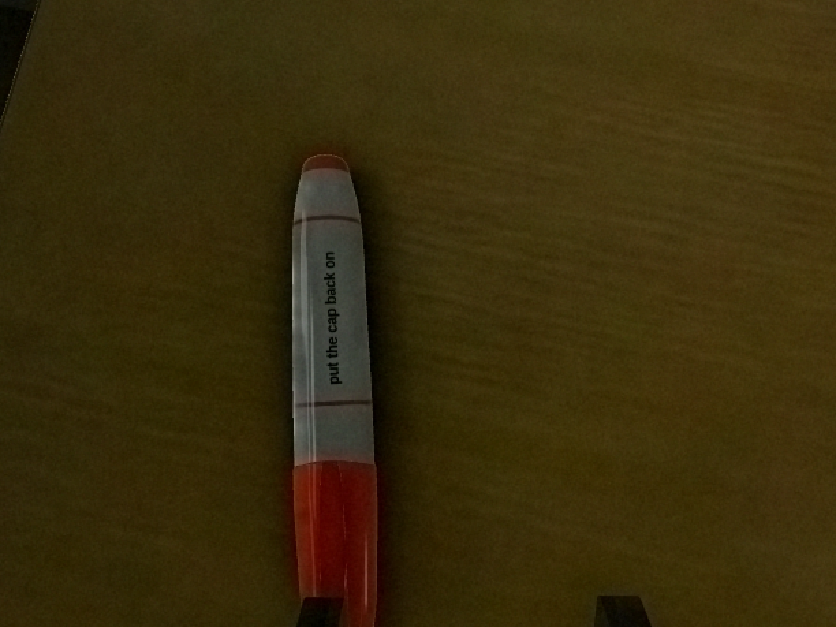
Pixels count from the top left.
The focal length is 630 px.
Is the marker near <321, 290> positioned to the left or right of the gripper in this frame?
left
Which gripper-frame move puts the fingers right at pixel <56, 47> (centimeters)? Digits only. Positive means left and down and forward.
[+12.5, -11.4, +11.7]
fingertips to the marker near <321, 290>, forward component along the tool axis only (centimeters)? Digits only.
6.7
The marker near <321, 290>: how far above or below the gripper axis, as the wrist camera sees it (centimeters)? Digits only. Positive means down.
-5.0
